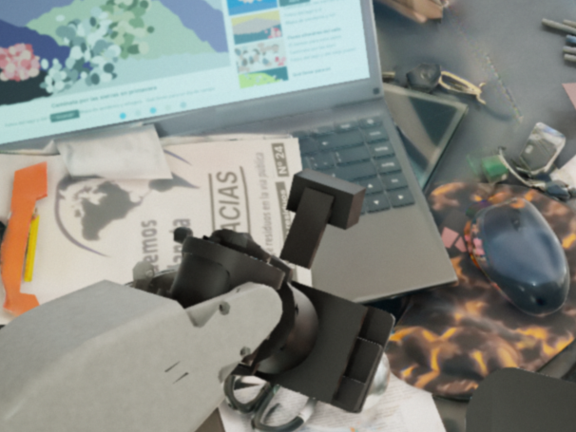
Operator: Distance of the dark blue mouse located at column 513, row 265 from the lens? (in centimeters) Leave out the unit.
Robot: 163
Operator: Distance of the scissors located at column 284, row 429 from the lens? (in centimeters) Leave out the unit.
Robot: 155
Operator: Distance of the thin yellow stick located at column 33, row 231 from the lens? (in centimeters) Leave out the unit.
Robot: 165
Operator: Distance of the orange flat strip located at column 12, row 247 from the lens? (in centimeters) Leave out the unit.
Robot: 164
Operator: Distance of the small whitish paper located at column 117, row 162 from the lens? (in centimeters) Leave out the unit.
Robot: 169
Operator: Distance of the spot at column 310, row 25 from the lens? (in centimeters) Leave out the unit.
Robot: 173
